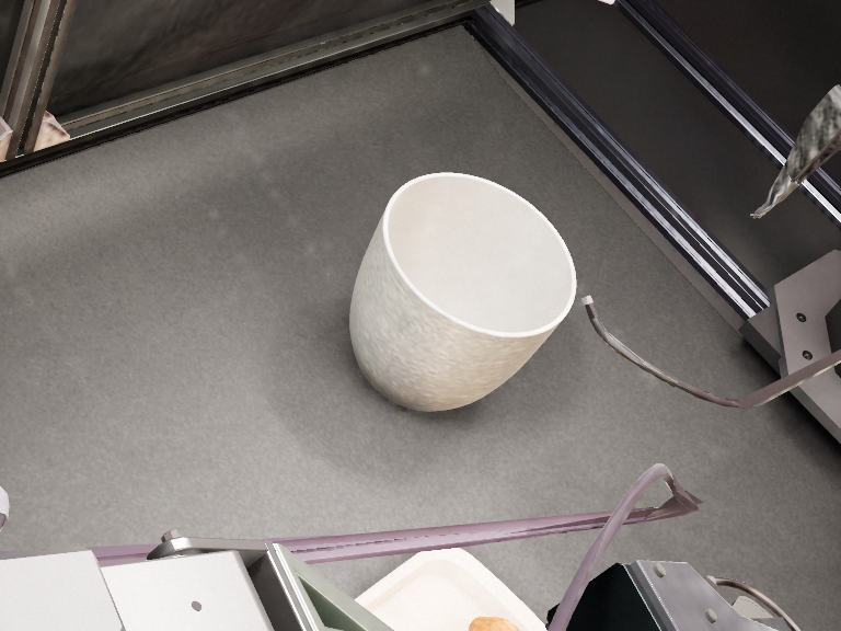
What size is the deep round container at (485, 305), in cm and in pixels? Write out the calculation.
True size: about 14.7 cm
Edge pixels: (409, 408), (509, 189)
Size in pixels = sqrt((509 - 409)^2 + (408 - 189)^2) = 241 px
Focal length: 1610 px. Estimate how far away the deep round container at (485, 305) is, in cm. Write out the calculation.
Distance from the camera = focal length * true size / size in pixels = 1610 * 14.7 / 241 = 98.2 cm
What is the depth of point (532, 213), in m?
0.980
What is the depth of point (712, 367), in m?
1.121
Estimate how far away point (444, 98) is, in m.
1.190
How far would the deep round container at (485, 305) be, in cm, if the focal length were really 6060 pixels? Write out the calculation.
Distance from the camera = focal length * true size / size in pixels = 6060 * 14.7 / 241 = 369.6 cm
